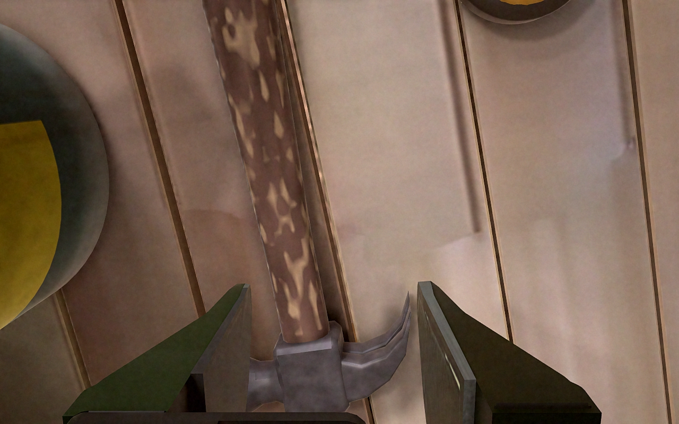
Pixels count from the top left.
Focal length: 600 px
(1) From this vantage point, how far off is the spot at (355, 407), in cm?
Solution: 34.0 cm
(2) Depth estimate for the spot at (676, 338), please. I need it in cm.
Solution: 31.8 cm
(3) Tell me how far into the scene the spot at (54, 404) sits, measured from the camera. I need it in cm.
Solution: 35.2 cm
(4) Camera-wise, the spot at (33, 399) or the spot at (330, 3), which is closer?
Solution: The spot at (330, 3)
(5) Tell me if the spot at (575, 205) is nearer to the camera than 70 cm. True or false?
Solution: True
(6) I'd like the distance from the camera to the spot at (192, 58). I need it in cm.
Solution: 30.4 cm
